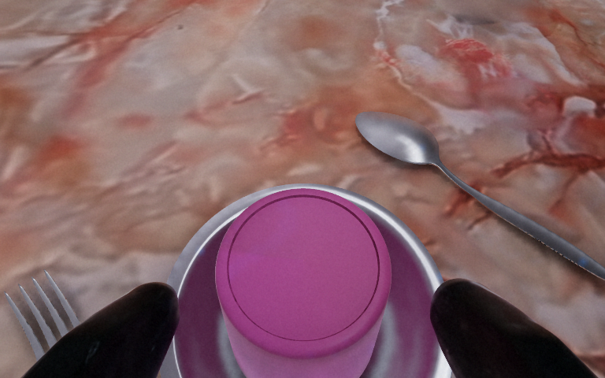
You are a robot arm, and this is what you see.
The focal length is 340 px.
camera proximity the silver spoon at column 387, row 133 vs the silver fork at column 28, row 332:
the silver fork
dist the spot at column 57, row 192 to the magenta cup at column 326, row 272:
21.3 cm
the magenta cup at column 326, row 272 range from camera:
10.2 cm
closest to lens, the spot at column 241, row 345 or the spot at column 569, row 344:
the spot at column 241, row 345
spatial distance the silver fork at column 28, row 332 to the silver spoon at column 387, row 133:
24.2 cm
camera distance difference the spot at column 106, row 216 vs the spot at column 460, row 288:
12.8 cm
the spot at column 57, row 192 depth (from camera):
22.7 cm
measured depth of the spot at column 400, row 53:
31.5 cm
